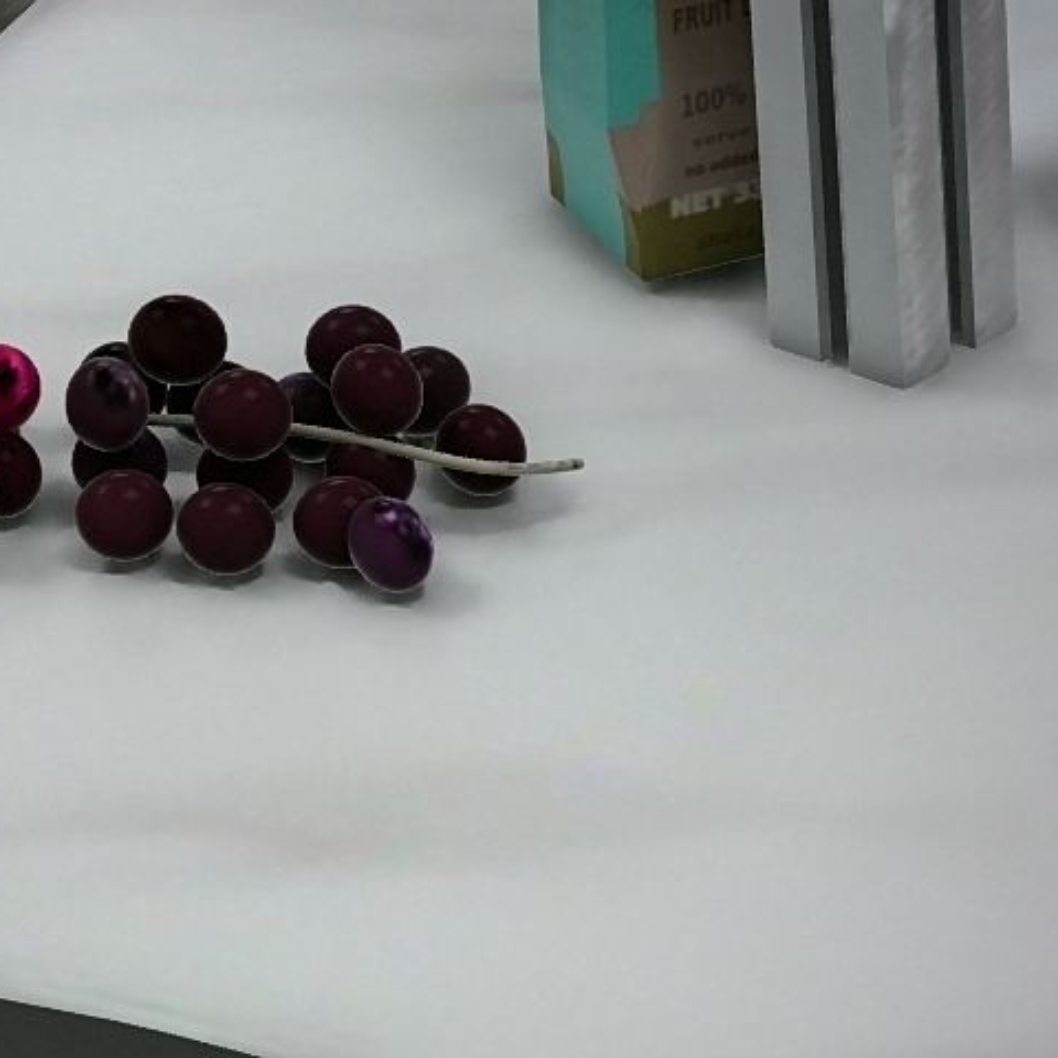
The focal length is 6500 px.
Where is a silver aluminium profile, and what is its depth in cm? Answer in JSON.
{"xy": [920, 247], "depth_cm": 137.9}
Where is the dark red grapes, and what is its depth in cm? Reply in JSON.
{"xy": [254, 461], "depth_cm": 135.2}
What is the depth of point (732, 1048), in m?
1.179
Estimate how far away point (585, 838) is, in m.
1.245
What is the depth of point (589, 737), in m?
1.277
